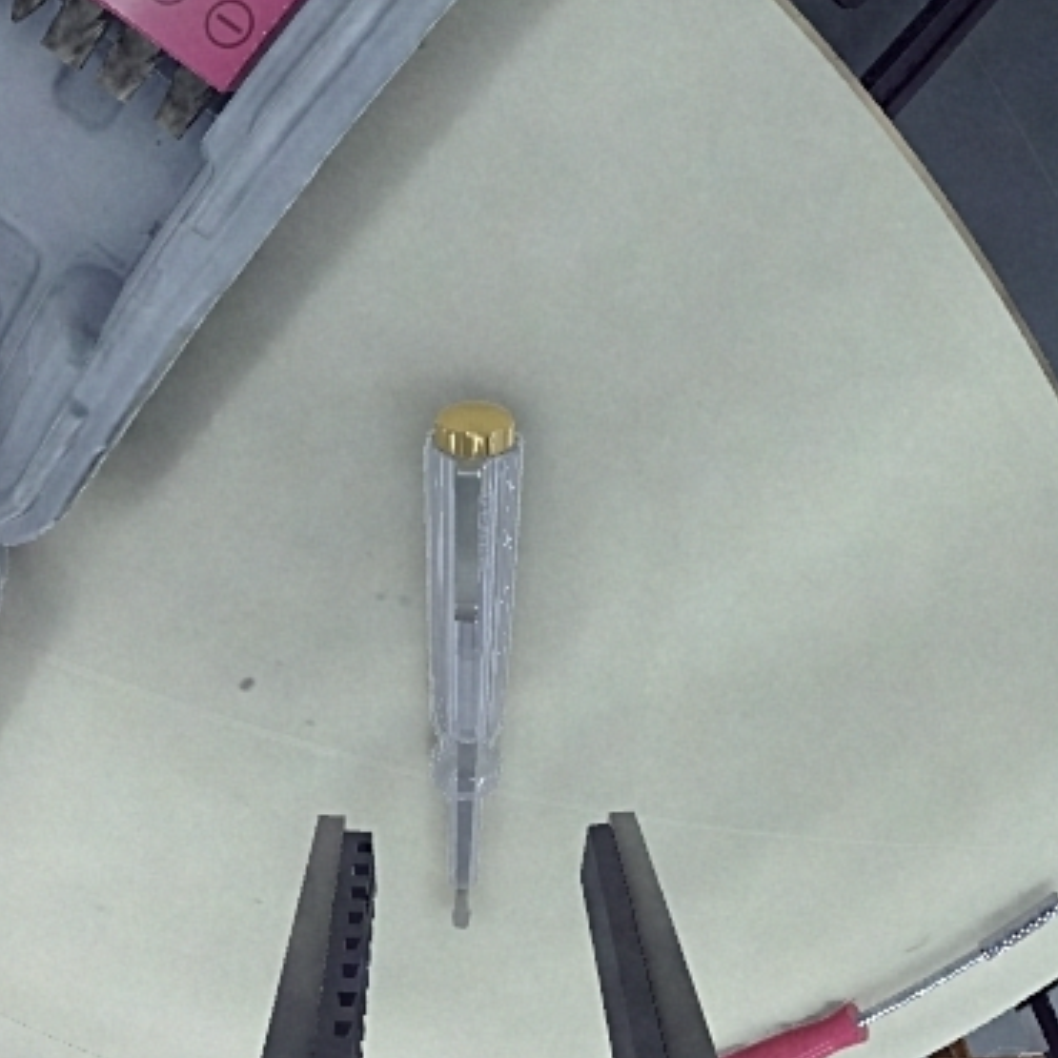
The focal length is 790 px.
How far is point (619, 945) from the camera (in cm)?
7.5
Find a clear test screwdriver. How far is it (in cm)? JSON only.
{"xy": [461, 570], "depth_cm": 10.5}
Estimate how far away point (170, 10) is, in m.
0.07
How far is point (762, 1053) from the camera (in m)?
0.22
